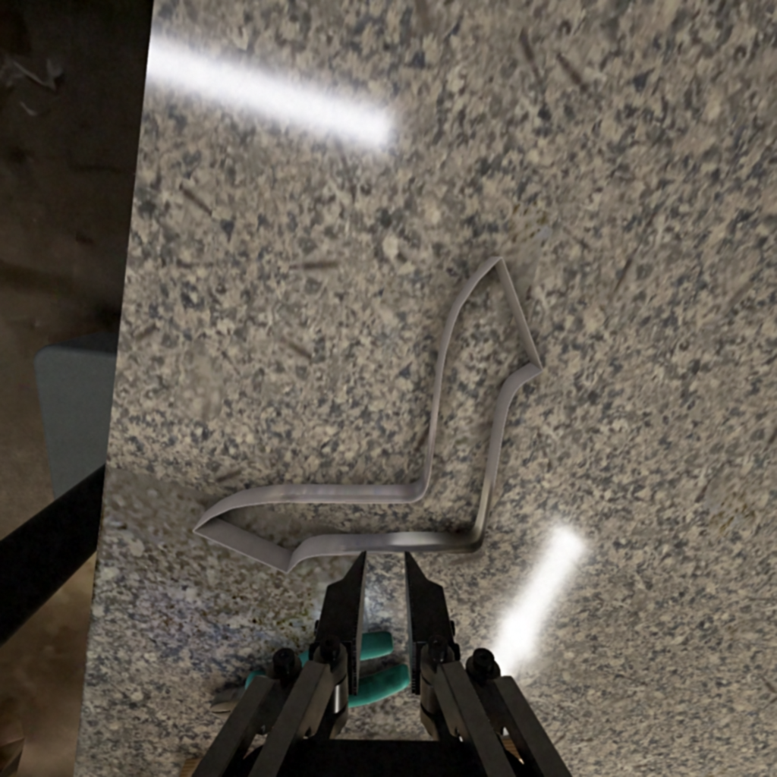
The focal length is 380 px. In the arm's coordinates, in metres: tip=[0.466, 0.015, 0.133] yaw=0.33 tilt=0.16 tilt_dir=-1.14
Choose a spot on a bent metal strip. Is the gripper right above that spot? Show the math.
Bent metal strip: at (364, 495)
Going straight down, the gripper lands at: (384, 467)
Offset right in the image ≈ -0.013 m
Offset up in the image ≈ -0.013 m
Image right, in the arm's axes = (cos(yaw), sin(yaw)) = (cos(0.33), sin(0.33)) = (0.946, 0.324)
Image up, in the arm's axes = (-sin(yaw), cos(yaw)) = (-0.324, 0.946)
Move = offset right · image right + offset up · image up = -0.013 · (0.946, 0.324) + (-0.013) · (-0.324, 0.946) = (-0.008, -0.017) m
Target = tip + move = (0.466, 0.015) + (-0.008, -0.017) = (0.458, -0.002) m
Distance to move = √((-0.008)² + (-0.017)²) = 0.019 m
Lined up (within 0.02 m)? 0.019 < 0.02, so yes
